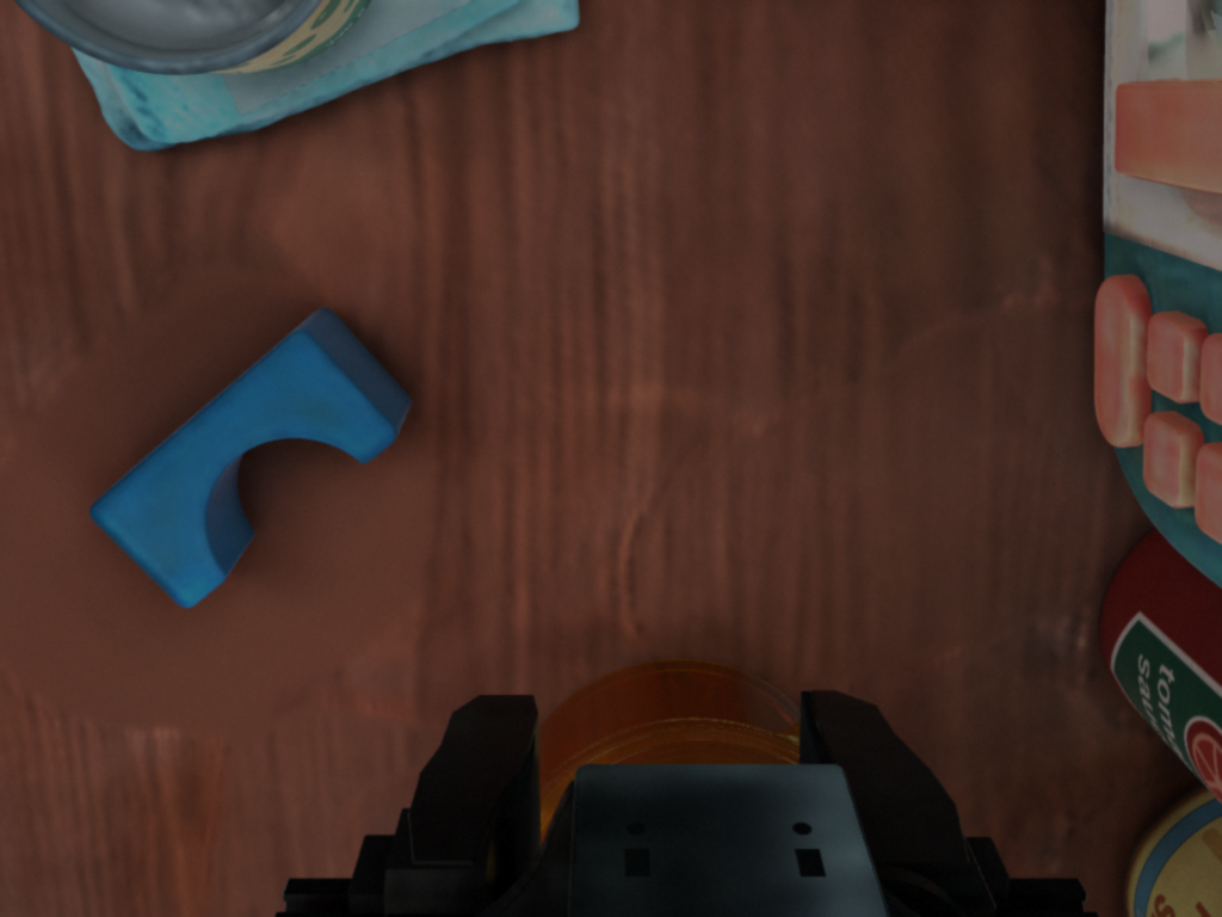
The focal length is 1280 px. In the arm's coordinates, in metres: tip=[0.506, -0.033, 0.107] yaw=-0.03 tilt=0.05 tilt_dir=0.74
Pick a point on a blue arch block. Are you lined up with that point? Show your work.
Blue arch block: pixel (189, 524)
Going straight down, the gripper lands at: (630, 510)
Gap right in the image ≈ -0.097 m
Gap up in the image ≈ 0.008 m
Image right, in the arm's axes = (cos(yaw), sin(yaw)) = (cos(-0.03), sin(-0.03)) = (1.000, -0.030)
Image up, in the arm's axes = (-sin(yaw), cos(yaw)) = (0.030, 1.000)
Move = gap right * image right + gap up * image up = -0.097 * (1.000, -0.030) + 0.008 * (0.030, 1.000) = (-0.097, 0.011) m
New position = tip + move = (0.506, -0.033) + (-0.097, 0.011) = (0.409, -0.022) m
Distance to move = sqrt((-0.097)^2 + 0.011^2) = 0.098 m
Lined up (within 0.02 m)? 0.098 >= 0.02, so no
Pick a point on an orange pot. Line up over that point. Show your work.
Orange pot: pixel (637, 691)
Going straight down, the gripper lands at: (630, 510)
Gap right in the image ≈ 0.001 m
Gap up in the image ≈ -0.040 m
Image right, in the arm's axes = (cos(yaw), sin(yaw)) = (cos(-0.03), sin(-0.03)) = (1.000, -0.030)
Image up, in the arm's axes = (-sin(yaw), cos(yaw)) = (0.030, 1.000)
Move = gap right * image right + gap up * image up = 0.001 * (1.000, -0.030) + (-0.040) * (0.030, 1.000) = (0.000, -0.040) m
New position = tip + move = (0.506, -0.033) + (0.000, -0.040) = (0.506, -0.073) m
Distance to move = sqrt(0.000^2 + (-0.040)^2) = 0.040 m
Lined up before moving (within 0.02 m)? 0.040 >= 0.02, so no
